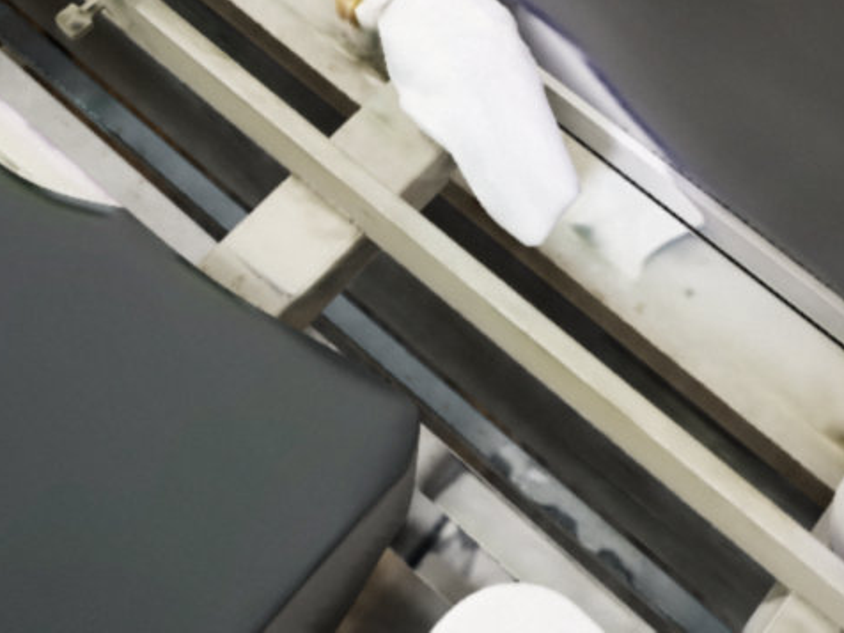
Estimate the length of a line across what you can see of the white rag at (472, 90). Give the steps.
Actual size ≈ 5.2 cm
Endpoints: (424, 131), (526, 46)
Size in the image = √((526 - 424)² + (131 - 46)²) = 133 px
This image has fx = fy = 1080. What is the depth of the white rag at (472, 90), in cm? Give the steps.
Distance = focal length · actual size / size in the image = 1080 · 5.2 / 133 = 42.2 cm
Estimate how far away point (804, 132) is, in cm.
37.0
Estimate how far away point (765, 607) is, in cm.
40.0
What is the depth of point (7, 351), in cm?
37.0
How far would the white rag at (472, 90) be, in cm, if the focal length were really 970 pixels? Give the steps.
Distance = focal length · actual size / size in the image = 970 · 5.2 / 133 = 37.9 cm
